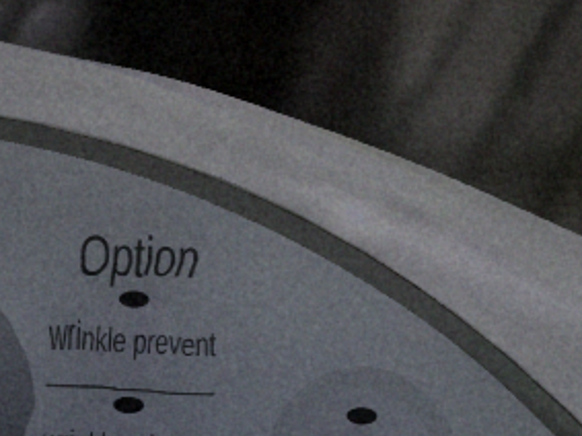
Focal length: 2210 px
I need to know which is nearer the camera, point [136, 284] or point [377, 103]. point [136, 284]
Can you tell if point [506, 188] is more than 40cm away from the camera? yes
Depth of point [375, 1] from the viewer? 74.9cm
Not the pixel distance, the real one: how far is point [110, 173] from point [136, 284]? 2.5cm
